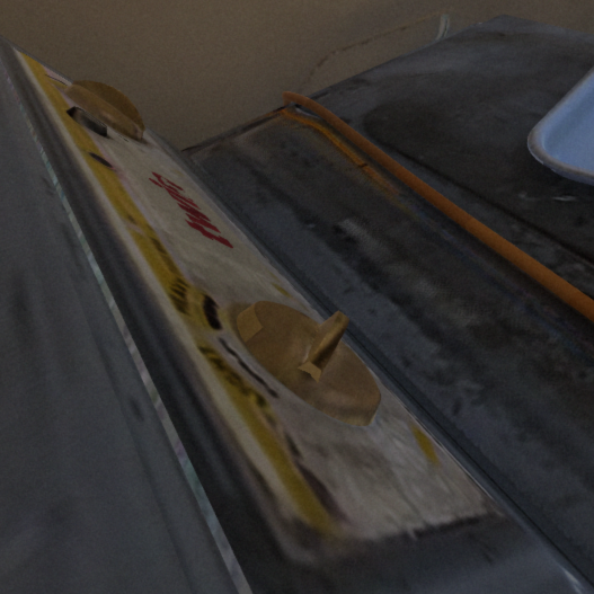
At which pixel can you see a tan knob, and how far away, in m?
(326, 381), 0.123 m

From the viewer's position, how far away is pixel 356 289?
274 millimetres

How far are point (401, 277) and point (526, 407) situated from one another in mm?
96

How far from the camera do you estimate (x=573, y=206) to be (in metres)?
0.269

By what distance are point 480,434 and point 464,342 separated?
48 millimetres

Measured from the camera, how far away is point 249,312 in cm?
13.8

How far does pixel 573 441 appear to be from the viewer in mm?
192

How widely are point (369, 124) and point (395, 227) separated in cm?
12.8

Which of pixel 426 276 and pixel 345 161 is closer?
pixel 426 276

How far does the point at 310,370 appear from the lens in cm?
12.2

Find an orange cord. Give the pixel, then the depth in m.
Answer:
(551,282), 0.226 m

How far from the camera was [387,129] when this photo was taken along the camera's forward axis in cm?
36.7

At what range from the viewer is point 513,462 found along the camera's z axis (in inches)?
7.63

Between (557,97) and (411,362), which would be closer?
(411,362)

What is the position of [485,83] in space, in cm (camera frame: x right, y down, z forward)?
(16.2, -18.2, 39.0)

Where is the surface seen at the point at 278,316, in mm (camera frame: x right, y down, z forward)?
(-5, 6, 140)

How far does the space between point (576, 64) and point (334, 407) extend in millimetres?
416

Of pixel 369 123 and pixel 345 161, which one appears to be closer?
pixel 345 161

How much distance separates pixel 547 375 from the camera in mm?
211
